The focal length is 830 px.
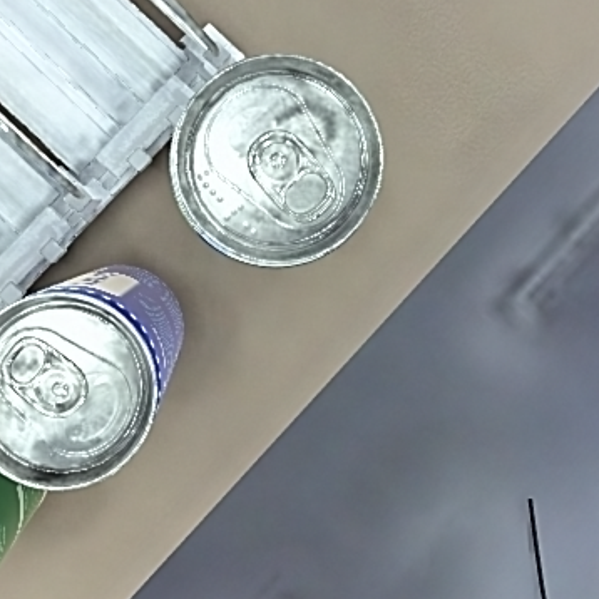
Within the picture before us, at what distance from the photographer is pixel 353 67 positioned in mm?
344

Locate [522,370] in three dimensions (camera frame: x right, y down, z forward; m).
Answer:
(0.331, 0.103, 1.296)

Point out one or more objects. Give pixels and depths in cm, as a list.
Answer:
- soda can [271, 168]: 21.3 cm
- blue water can [44, 399]: 21.8 cm

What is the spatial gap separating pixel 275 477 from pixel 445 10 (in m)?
1.016

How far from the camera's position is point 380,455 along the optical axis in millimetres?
1290

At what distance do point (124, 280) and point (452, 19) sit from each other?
179 mm

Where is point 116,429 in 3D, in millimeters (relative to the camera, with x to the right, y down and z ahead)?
(-49, 34, 221)

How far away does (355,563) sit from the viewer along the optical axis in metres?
1.302

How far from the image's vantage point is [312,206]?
0.707 feet

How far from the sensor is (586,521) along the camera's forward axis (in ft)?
4.350

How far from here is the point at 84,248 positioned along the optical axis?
34.1 centimetres

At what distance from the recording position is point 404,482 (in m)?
1.297

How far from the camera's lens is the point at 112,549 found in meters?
0.354

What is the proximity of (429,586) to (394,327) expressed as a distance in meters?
0.392
